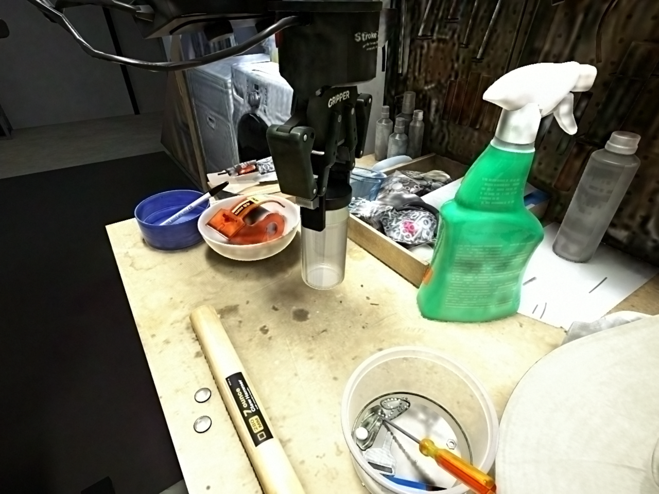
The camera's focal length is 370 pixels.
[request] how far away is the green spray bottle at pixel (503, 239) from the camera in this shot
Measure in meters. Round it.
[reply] 0.36 m
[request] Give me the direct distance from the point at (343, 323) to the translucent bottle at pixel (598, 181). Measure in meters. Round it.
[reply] 0.35 m
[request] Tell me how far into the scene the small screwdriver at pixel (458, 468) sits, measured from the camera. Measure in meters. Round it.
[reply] 0.23 m
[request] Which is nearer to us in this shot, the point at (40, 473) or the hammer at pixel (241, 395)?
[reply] the hammer at pixel (241, 395)
